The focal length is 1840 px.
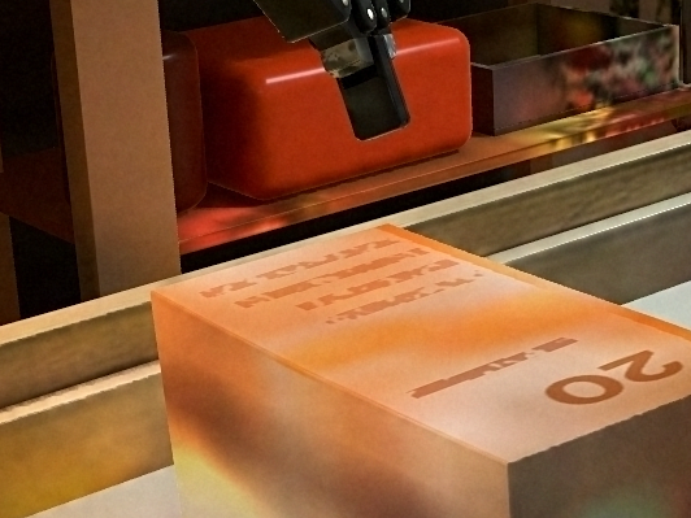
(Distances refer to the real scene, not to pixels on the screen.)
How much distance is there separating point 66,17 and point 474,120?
0.694m

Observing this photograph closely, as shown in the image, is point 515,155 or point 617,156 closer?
point 617,156

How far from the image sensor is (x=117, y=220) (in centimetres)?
200.3

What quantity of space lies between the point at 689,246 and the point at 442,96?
4.442 feet

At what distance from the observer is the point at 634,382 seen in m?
0.352

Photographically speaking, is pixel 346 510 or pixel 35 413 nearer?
pixel 346 510

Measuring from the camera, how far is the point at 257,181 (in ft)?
7.089

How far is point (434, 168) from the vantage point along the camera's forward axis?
90.14 inches

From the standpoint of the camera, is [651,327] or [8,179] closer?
[651,327]

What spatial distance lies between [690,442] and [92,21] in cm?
164.0

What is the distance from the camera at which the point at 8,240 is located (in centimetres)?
240.0

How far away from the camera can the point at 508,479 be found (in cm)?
32.3

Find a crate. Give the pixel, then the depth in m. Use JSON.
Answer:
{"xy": [511, 87], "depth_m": 2.408}

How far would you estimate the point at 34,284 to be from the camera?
8.555 feet

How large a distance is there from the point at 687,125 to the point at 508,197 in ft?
5.961

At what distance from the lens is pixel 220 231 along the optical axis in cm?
209.7

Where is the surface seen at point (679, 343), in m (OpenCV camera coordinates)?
(0.067, 0.017, 0.370)

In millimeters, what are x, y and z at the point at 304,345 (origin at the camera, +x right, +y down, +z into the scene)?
(-9, 18, 385)
